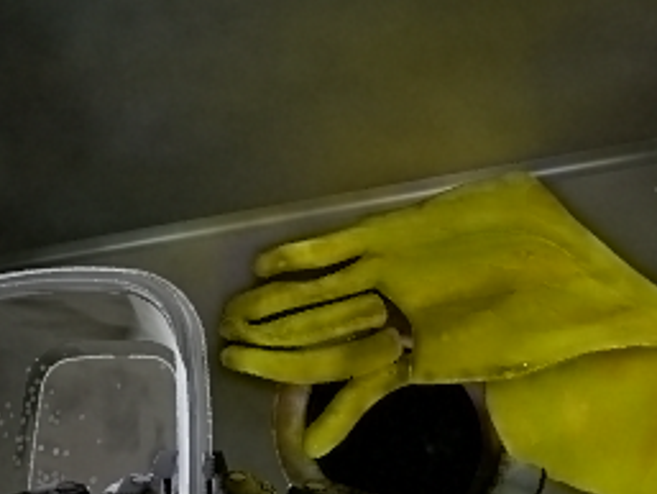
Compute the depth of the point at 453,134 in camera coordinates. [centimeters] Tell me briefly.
That's 24.7 cm.
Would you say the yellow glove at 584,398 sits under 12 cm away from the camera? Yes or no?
no
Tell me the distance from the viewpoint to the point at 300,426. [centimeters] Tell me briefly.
23.5 cm, roughly.
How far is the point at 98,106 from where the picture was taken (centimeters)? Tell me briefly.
About 16.7 cm from the camera.
